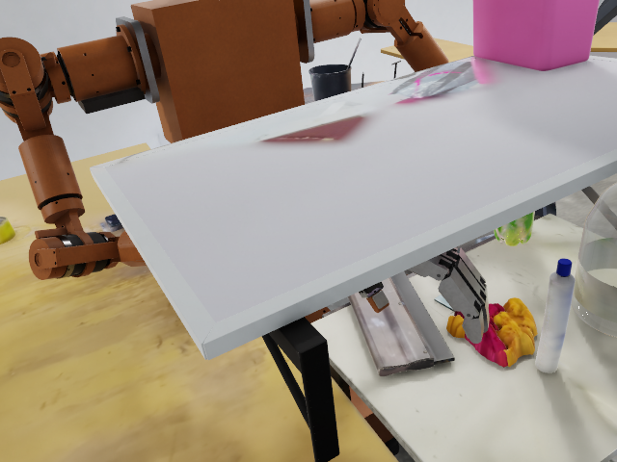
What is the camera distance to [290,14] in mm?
1093

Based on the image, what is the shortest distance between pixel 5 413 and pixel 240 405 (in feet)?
1.294

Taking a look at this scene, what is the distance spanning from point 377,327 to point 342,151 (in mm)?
459

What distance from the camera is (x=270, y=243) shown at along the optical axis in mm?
402

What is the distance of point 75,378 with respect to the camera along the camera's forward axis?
0.898 metres

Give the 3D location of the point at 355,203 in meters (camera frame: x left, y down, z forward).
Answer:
(-0.039, -0.023, 0.444)

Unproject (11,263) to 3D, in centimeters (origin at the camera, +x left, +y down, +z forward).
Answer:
(72.8, 7.9, 125.9)

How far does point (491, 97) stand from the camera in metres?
0.645

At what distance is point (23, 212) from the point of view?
1503 mm

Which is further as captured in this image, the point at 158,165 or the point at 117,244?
the point at 117,244

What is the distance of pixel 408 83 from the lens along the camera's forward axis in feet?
2.457

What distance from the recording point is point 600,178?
45.2 centimetres

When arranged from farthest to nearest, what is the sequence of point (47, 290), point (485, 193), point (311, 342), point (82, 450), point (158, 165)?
1. point (47, 290)
2. point (82, 450)
3. point (158, 165)
4. point (485, 193)
5. point (311, 342)

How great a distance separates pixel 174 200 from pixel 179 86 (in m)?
0.611

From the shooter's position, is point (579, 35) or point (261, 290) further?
point (579, 35)

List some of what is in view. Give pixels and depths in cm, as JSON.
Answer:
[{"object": "yellow cloth", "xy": [517, 334], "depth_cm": 87.4}, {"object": "white rectangular board", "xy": [217, 246], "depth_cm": 40.8}, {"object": "small yellow cylinder", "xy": [0, 235], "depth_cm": 133.8}]

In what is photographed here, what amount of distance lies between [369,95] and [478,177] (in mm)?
302

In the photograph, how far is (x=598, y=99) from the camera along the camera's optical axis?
0.592m
